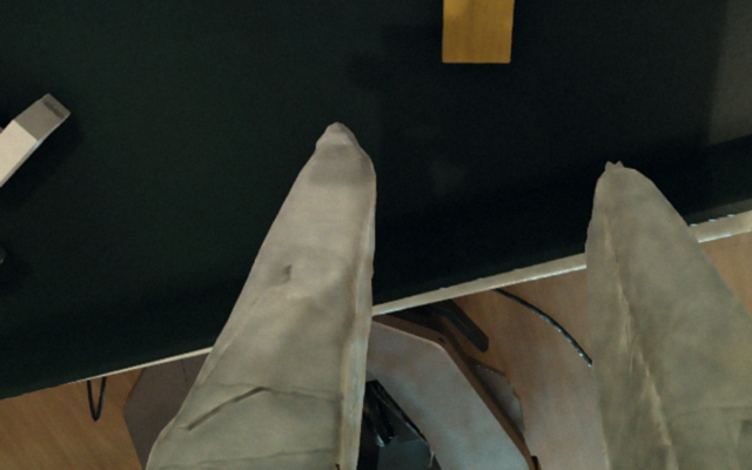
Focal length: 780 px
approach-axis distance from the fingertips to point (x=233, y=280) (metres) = 0.04
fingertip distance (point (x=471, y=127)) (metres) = 0.05
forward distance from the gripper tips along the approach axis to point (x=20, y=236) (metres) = 0.04
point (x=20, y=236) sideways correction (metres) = left by 0.10
